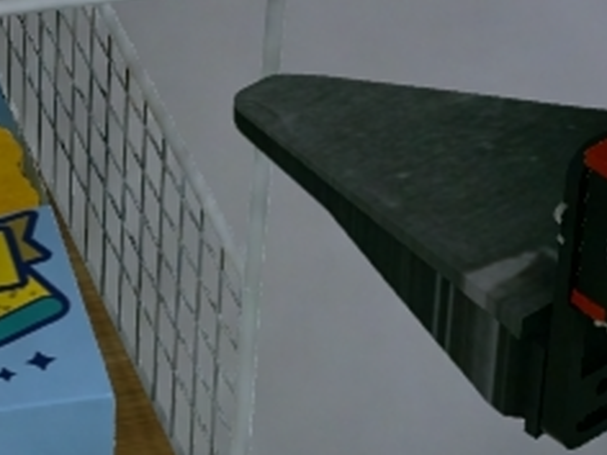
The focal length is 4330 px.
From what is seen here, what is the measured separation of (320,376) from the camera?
1.25 m

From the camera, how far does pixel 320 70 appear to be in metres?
1.18

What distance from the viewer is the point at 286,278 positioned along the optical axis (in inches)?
48.07

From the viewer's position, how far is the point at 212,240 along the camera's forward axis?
120.3cm

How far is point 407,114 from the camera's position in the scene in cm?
75.7

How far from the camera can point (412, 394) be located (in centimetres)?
126.5

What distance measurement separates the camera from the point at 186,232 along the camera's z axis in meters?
1.20

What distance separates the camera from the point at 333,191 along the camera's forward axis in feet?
2.44

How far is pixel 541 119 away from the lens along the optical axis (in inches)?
29.87
